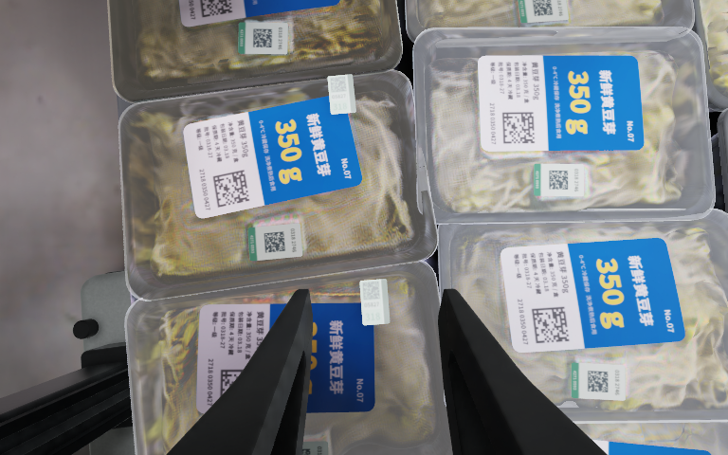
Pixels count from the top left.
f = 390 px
Query: gripper to the small green label at (336, 87): go left or go right?
Result: left
Query: I need to line up with point (515, 87). How far sideways?
Result: right: 89 mm
Query: Which direction and how far sideways to align the fingertips with point (696, 453)?
Result: right: 185 mm
